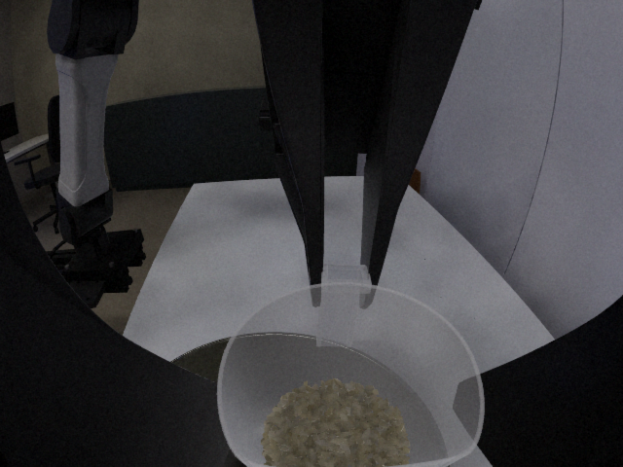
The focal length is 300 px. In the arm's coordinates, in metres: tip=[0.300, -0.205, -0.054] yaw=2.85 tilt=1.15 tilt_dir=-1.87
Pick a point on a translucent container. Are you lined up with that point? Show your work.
Translucent container: at (366, 402)
Going straight down, the gripper lands at: (342, 436)
Offset right in the image ≈ 0.011 m
Offset up in the image ≈ 0.014 m
Image right, in the arm's axes = (cos(yaw), sin(yaw)) = (cos(2.85), sin(2.85)) = (-0.958, 0.287)
Image up, in the arm's axes = (-sin(yaw), cos(yaw)) = (-0.287, -0.958)
Move = offset right × image right + offset up × image up = 0.011 × (-0.958, 0.287) + 0.014 × (-0.287, -0.958) = (-0.015, -0.010) m
New position = tip + move = (0.300, -0.205) + (-0.015, -0.010) = (0.285, -0.215) m
Length of the move = √((-0.015)² + (-0.010)²) = 0.018 m
Lined up (within 0.02 m)? 0.018 < 0.02, so yes
